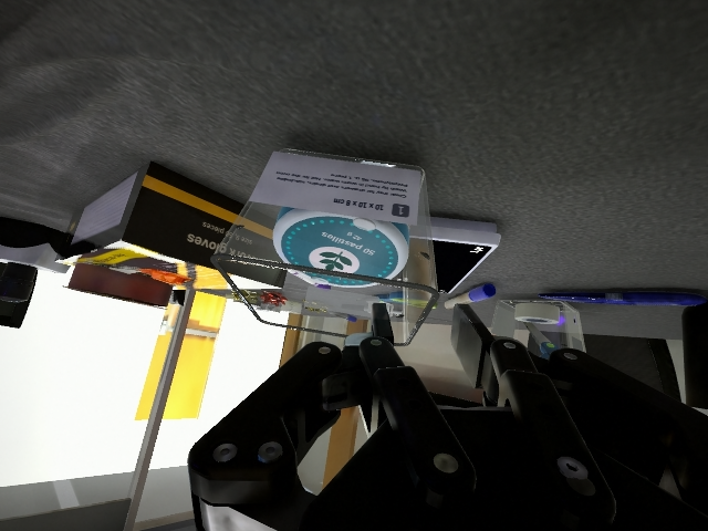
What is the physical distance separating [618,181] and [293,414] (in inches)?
7.43

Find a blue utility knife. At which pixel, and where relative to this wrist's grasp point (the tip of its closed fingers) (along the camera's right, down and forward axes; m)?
(576,297), offset (0.209, 0.006, 0.203)

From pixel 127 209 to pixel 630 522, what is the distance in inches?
10.91

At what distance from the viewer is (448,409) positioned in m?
0.09

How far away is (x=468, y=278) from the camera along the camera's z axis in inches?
15.92

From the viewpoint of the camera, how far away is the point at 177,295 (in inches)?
25.59

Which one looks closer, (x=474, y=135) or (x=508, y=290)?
(x=474, y=135)

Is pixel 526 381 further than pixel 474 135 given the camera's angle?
No

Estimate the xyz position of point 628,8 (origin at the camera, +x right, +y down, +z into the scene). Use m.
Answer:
(0.076, -0.071, 0.095)

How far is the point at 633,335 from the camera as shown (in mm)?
623

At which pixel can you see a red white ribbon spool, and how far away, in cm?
(135, 283), 34.7 cm

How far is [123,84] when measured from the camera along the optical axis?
0.16 metres

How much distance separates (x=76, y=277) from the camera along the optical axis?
1.113 ft

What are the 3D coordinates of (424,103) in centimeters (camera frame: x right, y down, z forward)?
(2.9, -6.7, 14.3)

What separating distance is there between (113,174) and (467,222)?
0.888 feet

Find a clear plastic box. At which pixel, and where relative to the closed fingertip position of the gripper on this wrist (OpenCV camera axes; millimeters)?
(337,218), offset (-40, -49, -12)

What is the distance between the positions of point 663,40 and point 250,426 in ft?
0.52

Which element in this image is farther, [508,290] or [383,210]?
[508,290]

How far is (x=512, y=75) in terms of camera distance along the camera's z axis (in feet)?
0.40

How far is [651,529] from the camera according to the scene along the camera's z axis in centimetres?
6.4

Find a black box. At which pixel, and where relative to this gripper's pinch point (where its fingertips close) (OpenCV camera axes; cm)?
[135, 229], offset (-17.4, -5.1, 5.4)
